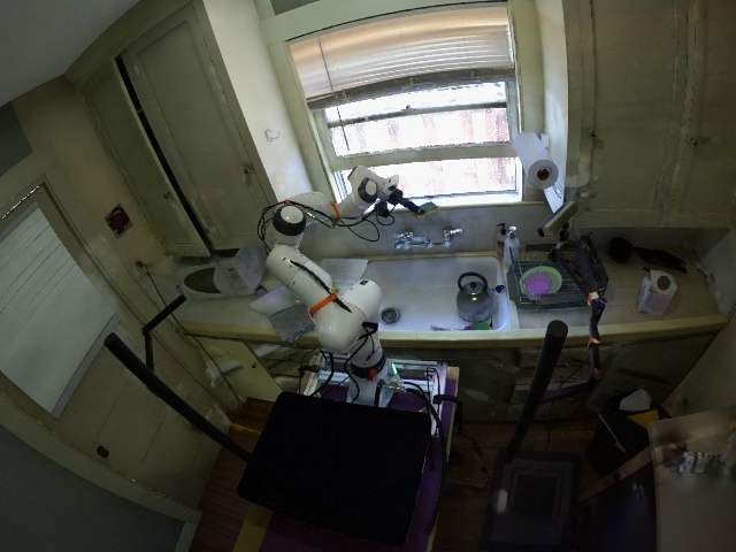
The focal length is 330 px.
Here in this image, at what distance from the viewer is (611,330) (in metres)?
1.07

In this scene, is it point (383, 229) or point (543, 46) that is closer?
point (543, 46)

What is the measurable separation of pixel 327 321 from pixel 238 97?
33.10 inches

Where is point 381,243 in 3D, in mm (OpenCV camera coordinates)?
(69, -171, 1726)

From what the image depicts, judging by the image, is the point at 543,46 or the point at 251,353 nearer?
the point at 543,46

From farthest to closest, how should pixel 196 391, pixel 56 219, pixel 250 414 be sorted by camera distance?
pixel 250 414
pixel 196 391
pixel 56 219

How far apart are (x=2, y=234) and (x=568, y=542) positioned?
118.78 inches

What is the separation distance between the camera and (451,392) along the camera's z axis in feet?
3.58

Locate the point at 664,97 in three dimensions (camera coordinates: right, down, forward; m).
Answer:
(0.957, -0.578, 0.658)

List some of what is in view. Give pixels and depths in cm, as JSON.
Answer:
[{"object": "window sash", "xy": [422, 152], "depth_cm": 140.1}, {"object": "window blinds", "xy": [435, 41], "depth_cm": 101.2}, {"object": "cabinet door", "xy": [642, 112], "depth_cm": 72.4}]

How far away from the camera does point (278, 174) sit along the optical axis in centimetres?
128.1

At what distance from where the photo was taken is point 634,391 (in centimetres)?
118.7

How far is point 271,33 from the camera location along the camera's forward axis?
3.531ft

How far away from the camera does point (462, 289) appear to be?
1.52m

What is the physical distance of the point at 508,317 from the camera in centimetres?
130.2

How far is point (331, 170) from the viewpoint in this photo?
1.56m

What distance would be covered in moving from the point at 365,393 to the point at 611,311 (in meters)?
1.07

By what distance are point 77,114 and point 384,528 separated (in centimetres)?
205.8
